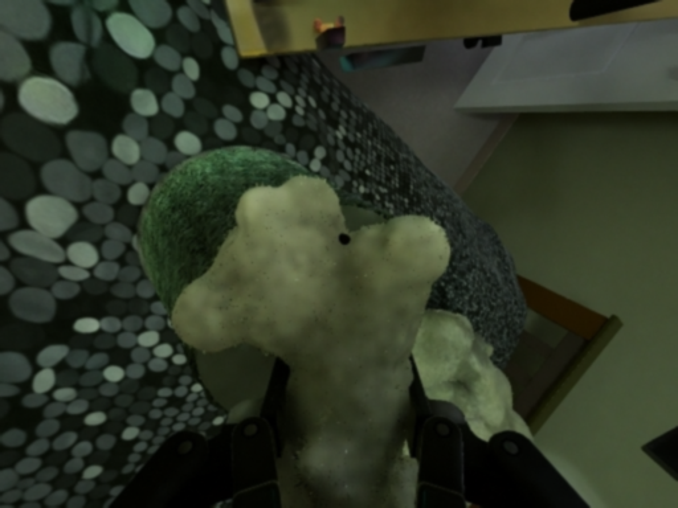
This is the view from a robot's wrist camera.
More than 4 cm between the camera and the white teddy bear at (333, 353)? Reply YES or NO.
YES
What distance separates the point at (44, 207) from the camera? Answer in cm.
34.6
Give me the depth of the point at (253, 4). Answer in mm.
359
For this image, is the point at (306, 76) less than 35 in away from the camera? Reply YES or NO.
YES
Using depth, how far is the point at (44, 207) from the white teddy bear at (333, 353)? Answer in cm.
41.2
